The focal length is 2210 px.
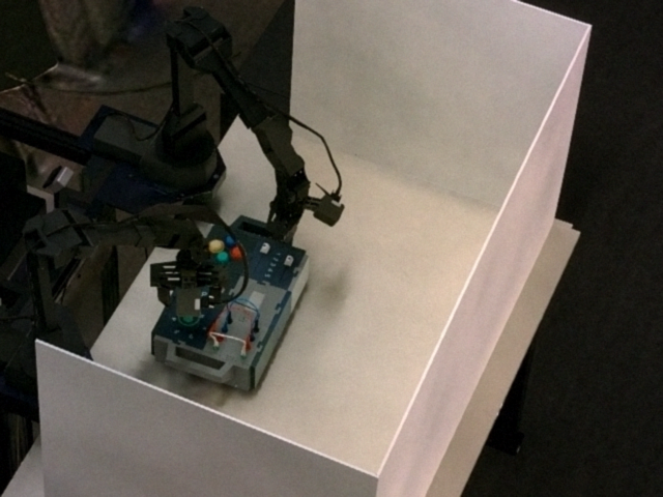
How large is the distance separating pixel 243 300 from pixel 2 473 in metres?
0.709

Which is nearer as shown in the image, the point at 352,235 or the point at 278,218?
the point at 278,218

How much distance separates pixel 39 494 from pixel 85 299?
25.01 inches

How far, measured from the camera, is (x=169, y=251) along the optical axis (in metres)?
4.581

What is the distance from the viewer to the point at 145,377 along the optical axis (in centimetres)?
438.0

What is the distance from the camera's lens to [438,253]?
4.607 metres

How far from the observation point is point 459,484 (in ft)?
13.963

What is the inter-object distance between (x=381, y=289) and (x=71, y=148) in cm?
71.0

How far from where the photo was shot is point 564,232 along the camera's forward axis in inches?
183.32

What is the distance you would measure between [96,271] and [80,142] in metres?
0.298

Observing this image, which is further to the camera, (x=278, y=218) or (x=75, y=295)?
(x=75, y=295)

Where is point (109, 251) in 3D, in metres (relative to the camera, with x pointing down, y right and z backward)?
(0.006, -0.479, -4.762)

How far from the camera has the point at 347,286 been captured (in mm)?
4543

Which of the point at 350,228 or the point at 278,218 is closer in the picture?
the point at 278,218

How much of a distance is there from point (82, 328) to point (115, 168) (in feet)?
1.332

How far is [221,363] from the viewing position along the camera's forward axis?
4.316 metres

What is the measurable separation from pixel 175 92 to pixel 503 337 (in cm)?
82.7

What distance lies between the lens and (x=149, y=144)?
4.562 m

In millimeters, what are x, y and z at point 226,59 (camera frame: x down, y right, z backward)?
(-363, -202, -4237)

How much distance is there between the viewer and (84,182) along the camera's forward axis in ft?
15.009

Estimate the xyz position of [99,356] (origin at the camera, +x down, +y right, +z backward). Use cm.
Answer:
(21.6, -46.2, -440.7)
